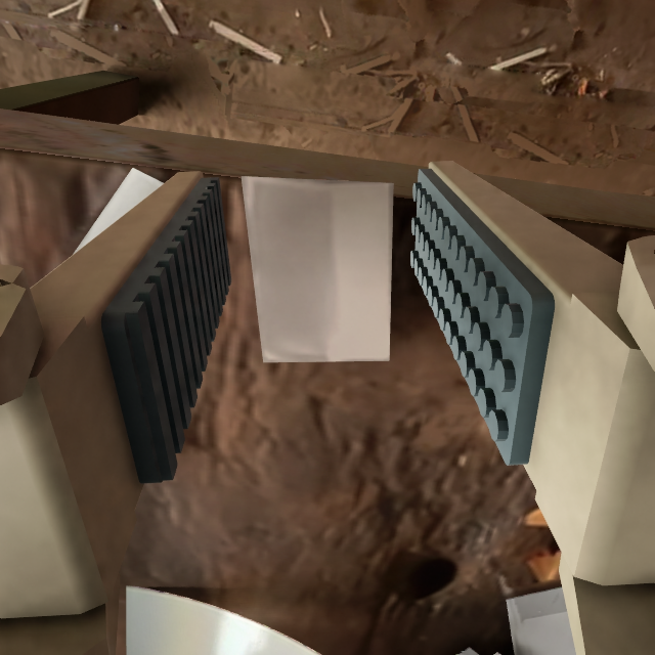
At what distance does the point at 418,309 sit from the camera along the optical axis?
0.123 metres

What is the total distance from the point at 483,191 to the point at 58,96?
0.670 meters

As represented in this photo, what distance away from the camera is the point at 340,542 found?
0.156m

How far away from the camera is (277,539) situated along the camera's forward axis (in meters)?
0.154

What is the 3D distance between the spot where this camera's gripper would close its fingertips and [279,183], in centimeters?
1.3

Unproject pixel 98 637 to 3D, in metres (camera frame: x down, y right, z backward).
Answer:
(0.024, -0.018, -0.044)

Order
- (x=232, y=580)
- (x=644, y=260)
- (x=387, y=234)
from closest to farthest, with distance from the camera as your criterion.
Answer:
(x=644, y=260) → (x=387, y=234) → (x=232, y=580)

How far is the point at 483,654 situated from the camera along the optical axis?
18.2cm

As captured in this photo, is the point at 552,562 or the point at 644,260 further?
the point at 552,562

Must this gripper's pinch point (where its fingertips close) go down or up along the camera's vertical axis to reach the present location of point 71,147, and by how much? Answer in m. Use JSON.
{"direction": "up", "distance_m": 0.017}

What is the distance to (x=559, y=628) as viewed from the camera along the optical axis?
173 mm

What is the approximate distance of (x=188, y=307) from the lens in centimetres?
6.8

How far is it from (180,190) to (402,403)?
7.5 centimetres

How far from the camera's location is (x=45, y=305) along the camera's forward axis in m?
0.048

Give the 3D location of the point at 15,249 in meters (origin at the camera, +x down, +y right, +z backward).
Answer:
(-0.016, -0.063, -0.113)

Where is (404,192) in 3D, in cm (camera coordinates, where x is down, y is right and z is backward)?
(-2.7, 1.6, -11.4)

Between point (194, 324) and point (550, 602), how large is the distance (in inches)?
5.92

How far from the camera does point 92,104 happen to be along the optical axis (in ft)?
2.350

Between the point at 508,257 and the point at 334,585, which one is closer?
the point at 508,257

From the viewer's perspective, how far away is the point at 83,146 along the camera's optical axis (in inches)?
4.42

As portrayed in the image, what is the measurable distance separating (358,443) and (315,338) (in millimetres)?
35

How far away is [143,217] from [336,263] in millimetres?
48

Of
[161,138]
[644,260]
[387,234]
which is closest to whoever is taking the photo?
[644,260]

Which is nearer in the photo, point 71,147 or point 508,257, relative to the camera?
point 508,257

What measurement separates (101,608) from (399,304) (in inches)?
3.46

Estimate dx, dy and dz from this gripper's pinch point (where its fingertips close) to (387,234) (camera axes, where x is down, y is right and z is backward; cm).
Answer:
(0.0, 1.3, -0.9)

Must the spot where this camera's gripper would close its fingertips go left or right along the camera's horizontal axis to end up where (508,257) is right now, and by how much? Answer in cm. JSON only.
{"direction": "right", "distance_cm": 2.0}
